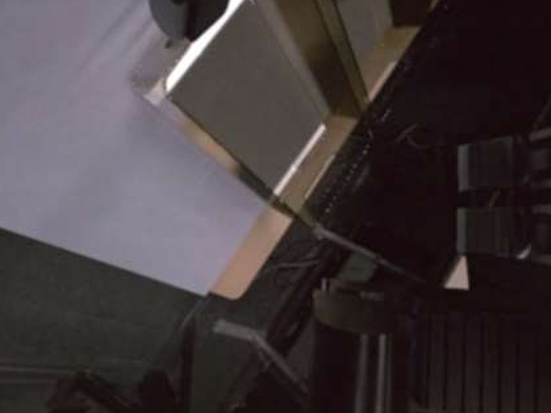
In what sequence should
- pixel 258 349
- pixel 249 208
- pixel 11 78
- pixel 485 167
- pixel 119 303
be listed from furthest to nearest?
1. pixel 258 349
2. pixel 119 303
3. pixel 249 208
4. pixel 11 78
5. pixel 485 167

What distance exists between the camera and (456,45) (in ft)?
4.18

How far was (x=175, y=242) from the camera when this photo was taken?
1.059ft

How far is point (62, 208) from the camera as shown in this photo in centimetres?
23.1

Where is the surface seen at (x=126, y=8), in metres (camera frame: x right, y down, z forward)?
(-0.119, -0.158, 0.216)

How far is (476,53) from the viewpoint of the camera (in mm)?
1357

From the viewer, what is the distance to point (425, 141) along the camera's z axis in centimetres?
134.7

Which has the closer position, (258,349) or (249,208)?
(249,208)

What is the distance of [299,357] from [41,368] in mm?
1040

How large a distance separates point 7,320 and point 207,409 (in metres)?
1.21

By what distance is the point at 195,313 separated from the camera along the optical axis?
4.004ft

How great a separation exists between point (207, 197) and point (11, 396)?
1079mm

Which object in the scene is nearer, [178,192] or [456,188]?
[178,192]

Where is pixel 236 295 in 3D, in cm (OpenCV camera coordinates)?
(-6.7, 14.8, 46.2)

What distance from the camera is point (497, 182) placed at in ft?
0.44

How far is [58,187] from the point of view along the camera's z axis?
22.4 cm

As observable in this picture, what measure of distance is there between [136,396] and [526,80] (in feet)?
6.73
